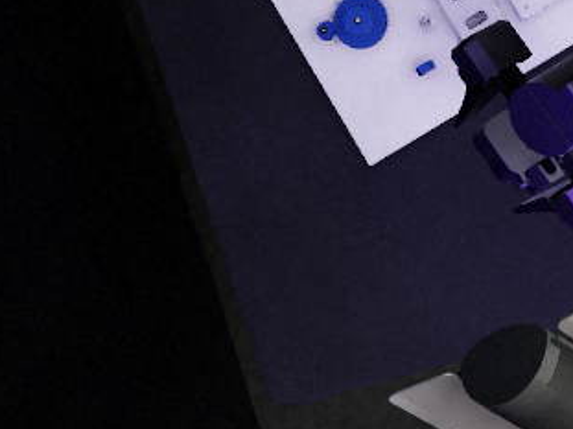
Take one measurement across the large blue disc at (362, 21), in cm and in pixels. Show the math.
True size ≈ 6.3 cm
Endpoints: (333, 12), (386, 29)
Size in the image = sqrt((386 - 333)^2 + (29 - 12)^2) = 56 px
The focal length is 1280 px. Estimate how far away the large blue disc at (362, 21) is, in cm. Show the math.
Depth = focal length * true size / size in the image = 1280 * 6.3 / 56 = 144.0 cm
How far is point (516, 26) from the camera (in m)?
1.372
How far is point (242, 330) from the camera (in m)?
2.378
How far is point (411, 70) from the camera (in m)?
1.407
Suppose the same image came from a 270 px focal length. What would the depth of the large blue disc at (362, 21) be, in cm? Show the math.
Depth = focal length * true size / size in the image = 270 * 6.3 / 56 = 30.4 cm
